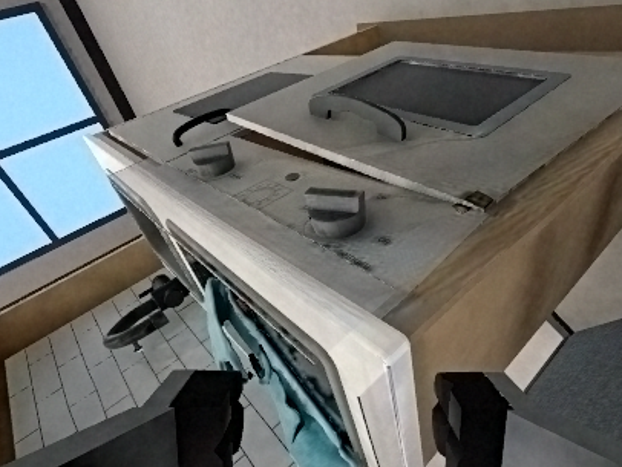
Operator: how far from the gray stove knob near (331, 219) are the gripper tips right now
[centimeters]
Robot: About 16.1 centimeters straight-line.
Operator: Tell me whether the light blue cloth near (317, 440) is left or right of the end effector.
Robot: Should be left.
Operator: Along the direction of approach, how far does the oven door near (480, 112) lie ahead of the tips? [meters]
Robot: Looks like 0.283 meters.
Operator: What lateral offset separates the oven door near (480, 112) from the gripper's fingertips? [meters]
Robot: It comes to 0.137 meters to the right.
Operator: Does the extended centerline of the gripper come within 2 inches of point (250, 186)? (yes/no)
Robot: no
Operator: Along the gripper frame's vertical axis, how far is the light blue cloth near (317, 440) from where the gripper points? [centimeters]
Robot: The gripper should go 16.6 centimeters down.
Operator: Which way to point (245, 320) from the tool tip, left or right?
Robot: Pretty sure it's left.
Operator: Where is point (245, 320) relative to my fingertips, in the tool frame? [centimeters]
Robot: It's 7.3 centimeters to the left, 6.3 centimeters down and 22.3 centimeters forward.
